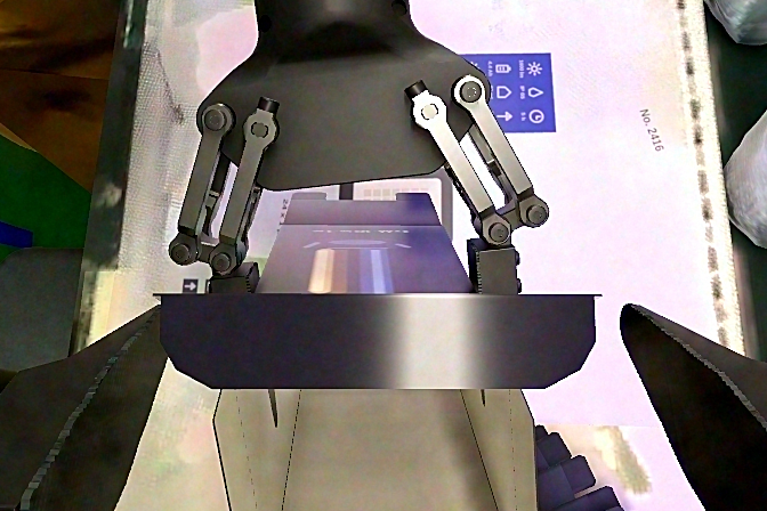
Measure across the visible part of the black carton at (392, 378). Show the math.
Physical span ≈ 6.0 cm
Opposite edges: (191, 378), (564, 378)
Span in the image = 564 - 191 = 373 px
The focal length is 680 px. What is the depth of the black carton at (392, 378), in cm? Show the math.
Distance from the camera = focal length × physical span / span in the image = 680 × 6.0 / 373 = 10.9 cm
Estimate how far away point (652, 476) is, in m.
0.402
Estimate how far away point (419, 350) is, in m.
0.110
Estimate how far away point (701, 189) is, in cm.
44.9
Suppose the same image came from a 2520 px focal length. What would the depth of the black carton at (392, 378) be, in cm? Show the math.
Distance from the camera = focal length × physical span / span in the image = 2520 × 6.0 / 373 = 40.5 cm
